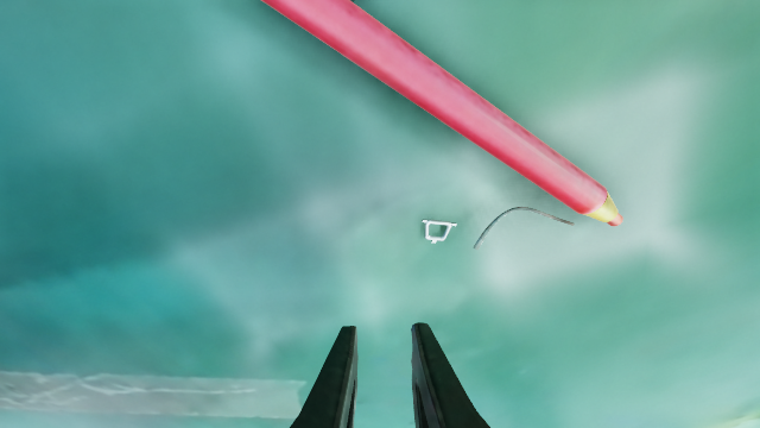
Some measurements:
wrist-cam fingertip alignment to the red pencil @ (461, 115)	20 mm to the right, 68 mm up.
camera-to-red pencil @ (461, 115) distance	76 mm.
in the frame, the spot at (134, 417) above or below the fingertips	Below.
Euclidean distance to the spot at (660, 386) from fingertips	178 mm.
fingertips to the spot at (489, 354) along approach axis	25 mm.
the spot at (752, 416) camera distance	179 mm.
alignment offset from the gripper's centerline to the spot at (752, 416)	231 mm to the right, 116 mm down.
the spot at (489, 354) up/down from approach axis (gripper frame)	51 mm down.
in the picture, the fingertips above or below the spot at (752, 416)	Above.
